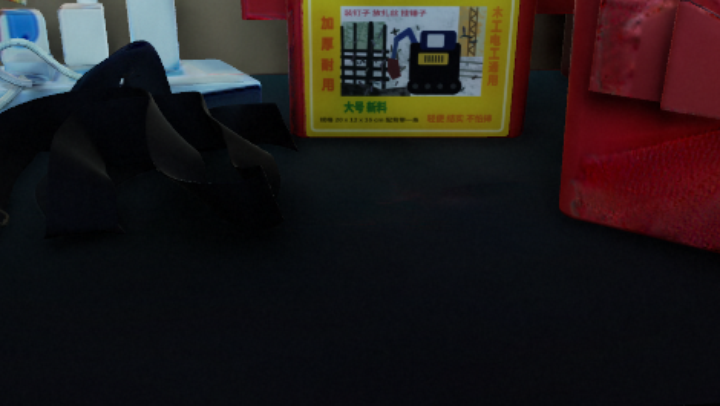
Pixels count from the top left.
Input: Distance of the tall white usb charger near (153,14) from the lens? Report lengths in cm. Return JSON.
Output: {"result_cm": 57.3}
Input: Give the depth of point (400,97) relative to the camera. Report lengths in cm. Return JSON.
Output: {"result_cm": 50.8}
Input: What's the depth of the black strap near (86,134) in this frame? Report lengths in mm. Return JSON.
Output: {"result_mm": 452}
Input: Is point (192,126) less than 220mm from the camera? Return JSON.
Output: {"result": false}
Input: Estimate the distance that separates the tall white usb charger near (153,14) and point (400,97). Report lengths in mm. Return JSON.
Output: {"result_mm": 191}
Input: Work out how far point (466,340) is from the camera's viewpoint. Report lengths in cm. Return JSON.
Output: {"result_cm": 31.3}
